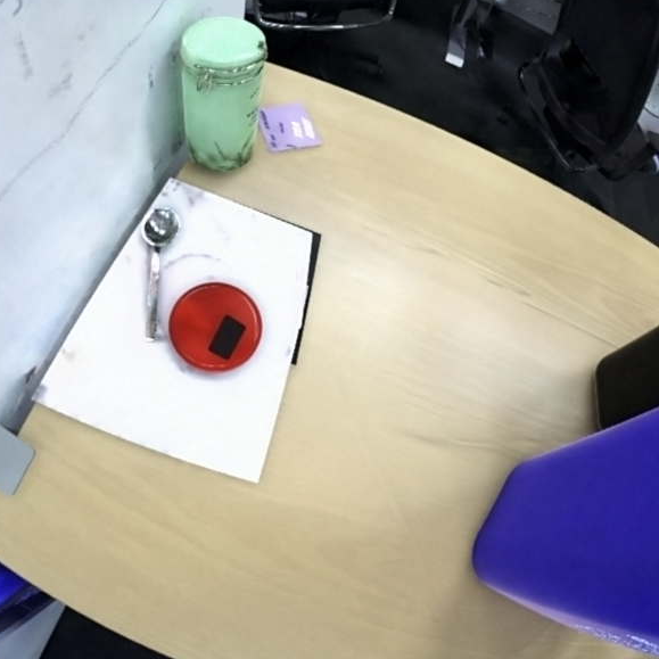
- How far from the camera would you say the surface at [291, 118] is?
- 55.4 cm.
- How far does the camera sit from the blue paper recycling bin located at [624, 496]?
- 26.4 cm.
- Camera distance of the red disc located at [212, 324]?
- 42.1 cm.
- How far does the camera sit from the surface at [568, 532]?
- 30.0 cm.
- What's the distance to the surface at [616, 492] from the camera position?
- 27.6 cm.
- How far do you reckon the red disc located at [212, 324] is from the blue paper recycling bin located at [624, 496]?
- 38.2 cm.
